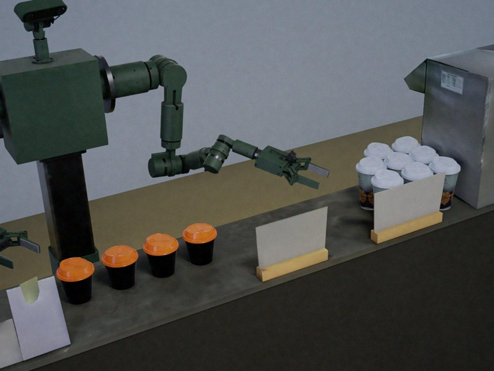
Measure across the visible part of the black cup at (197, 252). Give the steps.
Real size ≈ 6.9 cm
Opposite edges: (188, 253), (213, 251)
Apparent size = √((213 - 188)² + (253 - 251)²) = 25 px
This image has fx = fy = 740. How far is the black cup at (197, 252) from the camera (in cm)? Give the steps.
Distance = focal length × real size / apparent size = 740 × 6.9 / 25 = 204.2 cm
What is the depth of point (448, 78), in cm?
224.2
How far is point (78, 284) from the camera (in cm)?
185.0
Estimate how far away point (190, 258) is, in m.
2.039
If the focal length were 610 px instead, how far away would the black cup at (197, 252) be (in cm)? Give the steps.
Distance = focal length × real size / apparent size = 610 × 6.9 / 25 = 168.4 cm
